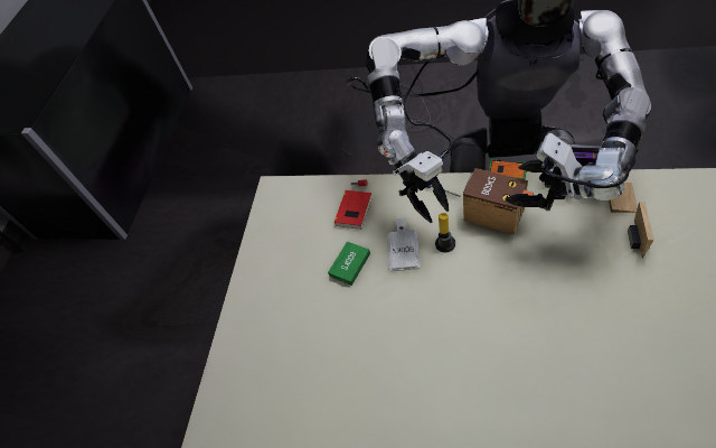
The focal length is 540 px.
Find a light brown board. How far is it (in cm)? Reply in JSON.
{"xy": [644, 234], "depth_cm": 104.8}
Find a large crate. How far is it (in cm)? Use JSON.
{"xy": [483, 192], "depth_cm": 112.8}
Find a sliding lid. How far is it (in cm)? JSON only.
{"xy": [401, 260], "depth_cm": 116.8}
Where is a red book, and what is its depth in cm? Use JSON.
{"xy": [360, 201], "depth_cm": 127.5}
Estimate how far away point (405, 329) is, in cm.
108.3
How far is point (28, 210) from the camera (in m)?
2.29
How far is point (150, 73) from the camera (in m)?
2.58
